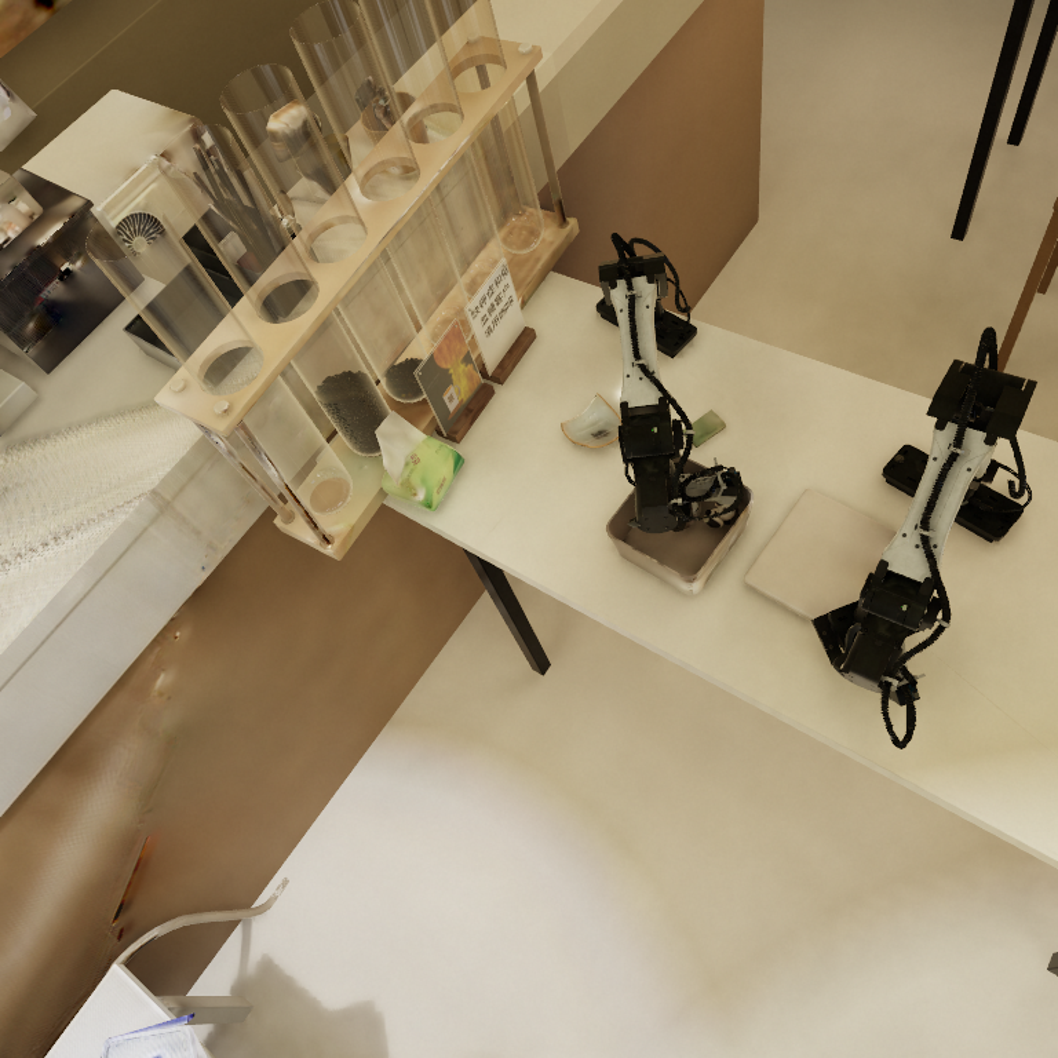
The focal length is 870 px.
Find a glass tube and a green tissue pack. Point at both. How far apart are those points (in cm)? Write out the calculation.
Glass tube: pixel (175, 274), depth: about 105.7 cm
Green tissue pack: pixel (411, 467), depth: about 151.1 cm
Difference in the image plane: about 30.1 cm
Depth difference = 151.1 - 105.7 = 45.4 cm
Straight-line distance = sqrt(difference in the image plane^2 + depth difference^2) = sqrt(30.1^2 + 45.4^2) = 54.5 cm
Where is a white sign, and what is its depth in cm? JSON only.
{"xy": [495, 345], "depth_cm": 162.3}
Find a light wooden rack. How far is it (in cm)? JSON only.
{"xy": [431, 160], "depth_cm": 139.0}
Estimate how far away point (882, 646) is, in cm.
105.1
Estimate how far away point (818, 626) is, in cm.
120.4
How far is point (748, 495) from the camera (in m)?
1.367
